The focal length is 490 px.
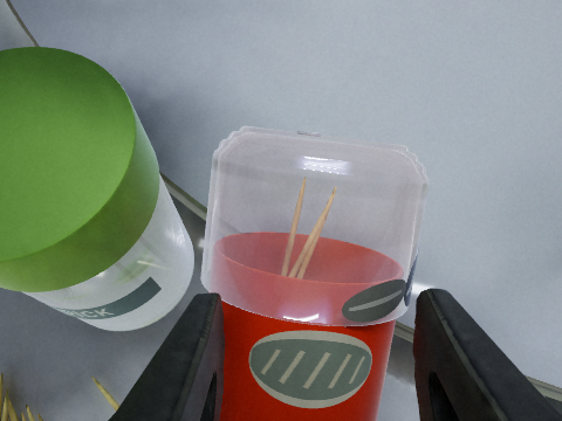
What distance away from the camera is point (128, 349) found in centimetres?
16.2

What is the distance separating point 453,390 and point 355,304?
0.024 metres

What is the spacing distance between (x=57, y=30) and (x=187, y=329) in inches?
5.66

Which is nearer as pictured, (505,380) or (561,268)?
(505,380)

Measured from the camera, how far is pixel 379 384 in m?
0.109

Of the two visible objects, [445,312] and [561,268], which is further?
[561,268]

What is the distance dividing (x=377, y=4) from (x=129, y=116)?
0.123m

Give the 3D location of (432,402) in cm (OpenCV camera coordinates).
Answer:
(2.8, 3.5, 8.9)

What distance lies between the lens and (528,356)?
0.434ft

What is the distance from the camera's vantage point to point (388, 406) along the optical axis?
15.4 cm

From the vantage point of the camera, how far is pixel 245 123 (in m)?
0.163

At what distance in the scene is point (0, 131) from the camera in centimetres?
9.8

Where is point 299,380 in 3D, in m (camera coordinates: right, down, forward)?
(0.004, 0.034, 0.098)

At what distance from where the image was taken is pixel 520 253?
14.4 centimetres

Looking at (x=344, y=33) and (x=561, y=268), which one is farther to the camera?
(x=344, y=33)

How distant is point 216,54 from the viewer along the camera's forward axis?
0.571 ft
